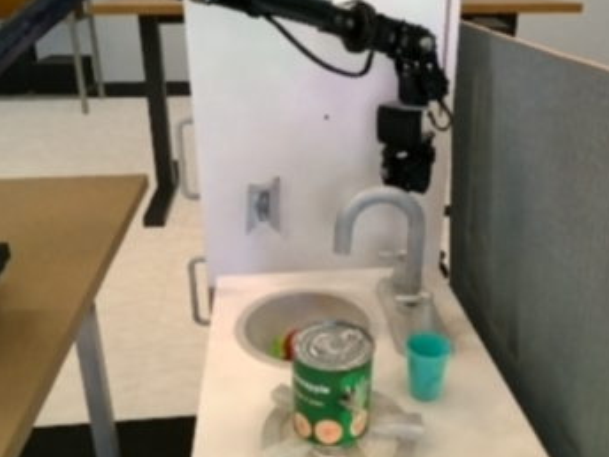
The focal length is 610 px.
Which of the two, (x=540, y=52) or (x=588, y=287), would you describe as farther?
(x=540, y=52)

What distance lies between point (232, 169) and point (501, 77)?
33.1 cm

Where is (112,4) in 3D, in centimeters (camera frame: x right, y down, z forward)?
(-57.0, -66.7, 183.4)

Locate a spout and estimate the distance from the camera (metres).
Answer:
[347,224], 0.636 metres

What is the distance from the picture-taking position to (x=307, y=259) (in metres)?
0.80

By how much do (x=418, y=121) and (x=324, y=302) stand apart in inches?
9.88

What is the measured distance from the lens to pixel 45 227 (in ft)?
2.36

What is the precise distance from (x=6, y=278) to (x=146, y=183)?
29.3cm

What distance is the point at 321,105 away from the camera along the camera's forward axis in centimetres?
72.0

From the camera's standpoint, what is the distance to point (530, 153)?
615 mm

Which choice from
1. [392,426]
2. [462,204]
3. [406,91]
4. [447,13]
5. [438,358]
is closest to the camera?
[392,426]

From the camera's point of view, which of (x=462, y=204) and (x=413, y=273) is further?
(x=462, y=204)

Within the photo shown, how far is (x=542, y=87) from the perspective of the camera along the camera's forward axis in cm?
57.0

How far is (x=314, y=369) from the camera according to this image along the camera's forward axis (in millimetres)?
464

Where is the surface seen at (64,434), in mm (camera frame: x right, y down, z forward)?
(-473, 407, 1256)

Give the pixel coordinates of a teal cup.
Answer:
(427, 358)

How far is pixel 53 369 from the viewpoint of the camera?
49.3cm

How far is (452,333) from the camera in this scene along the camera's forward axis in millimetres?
673

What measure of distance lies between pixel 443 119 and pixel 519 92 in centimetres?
12.4
